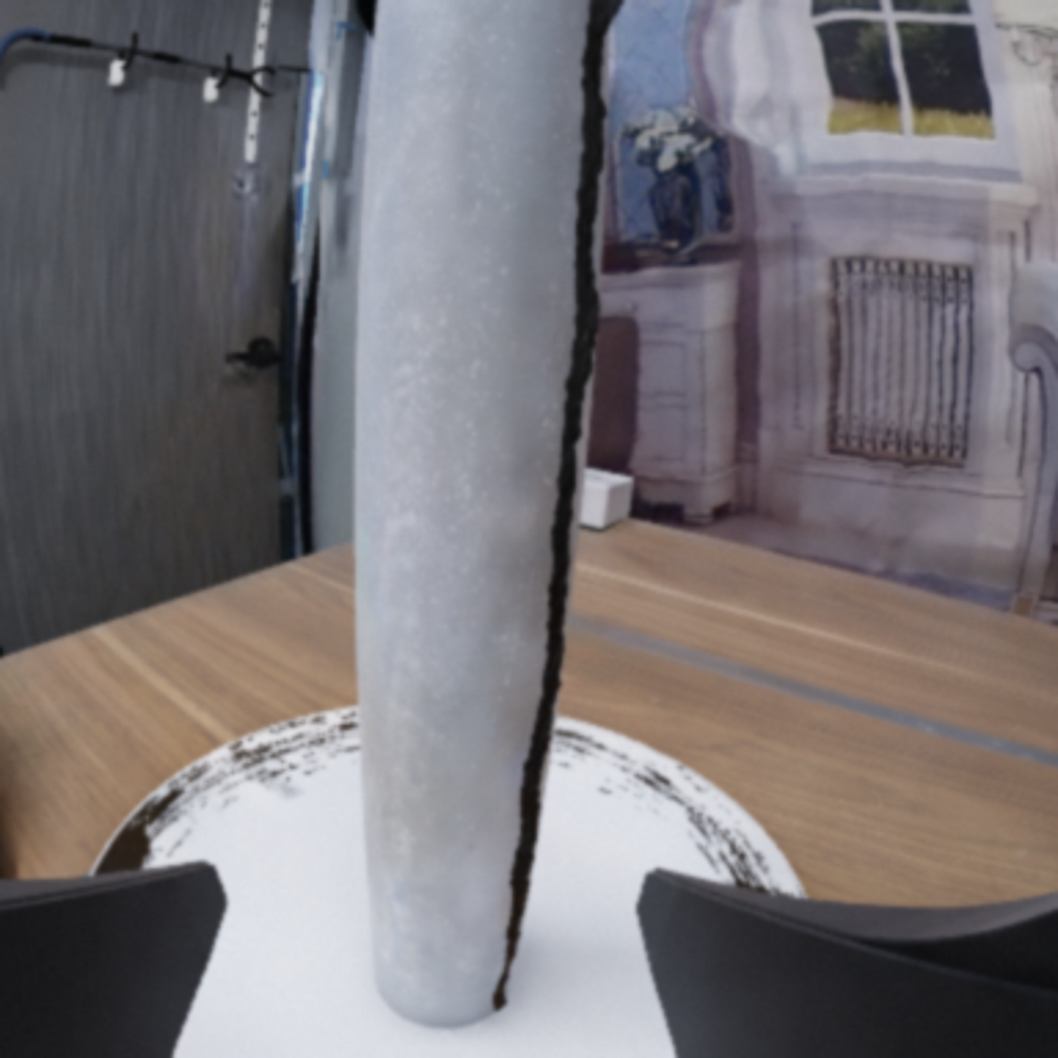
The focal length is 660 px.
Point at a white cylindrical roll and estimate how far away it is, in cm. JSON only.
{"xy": [511, 111], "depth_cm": 8.9}
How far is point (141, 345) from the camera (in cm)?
145.7
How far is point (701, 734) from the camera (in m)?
0.33
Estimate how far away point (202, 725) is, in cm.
31.1
